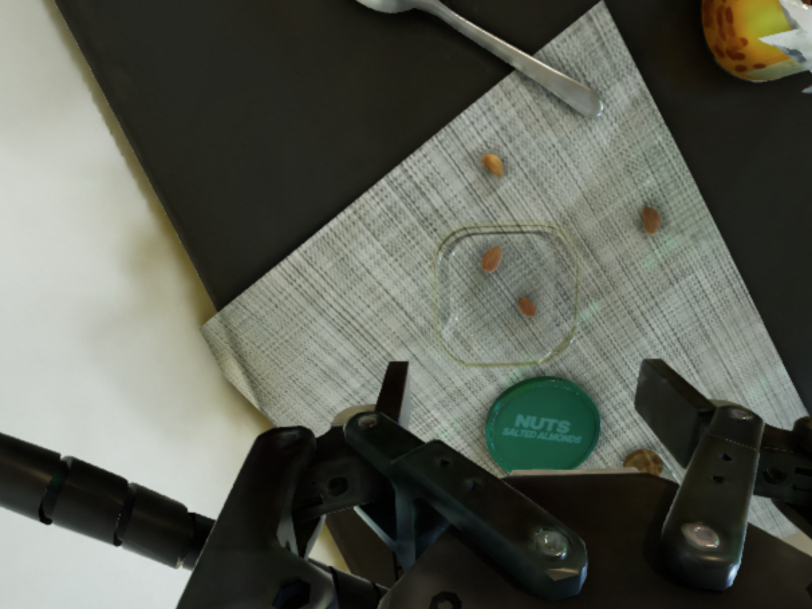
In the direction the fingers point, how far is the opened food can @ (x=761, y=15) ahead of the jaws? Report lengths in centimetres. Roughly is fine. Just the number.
8

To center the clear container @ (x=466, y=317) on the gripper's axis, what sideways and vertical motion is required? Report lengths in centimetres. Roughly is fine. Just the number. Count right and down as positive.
(-1, 2)

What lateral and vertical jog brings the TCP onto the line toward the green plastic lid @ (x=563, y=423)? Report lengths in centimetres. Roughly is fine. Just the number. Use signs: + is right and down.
(6, 10)

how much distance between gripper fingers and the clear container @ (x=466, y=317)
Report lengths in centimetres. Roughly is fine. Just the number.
12

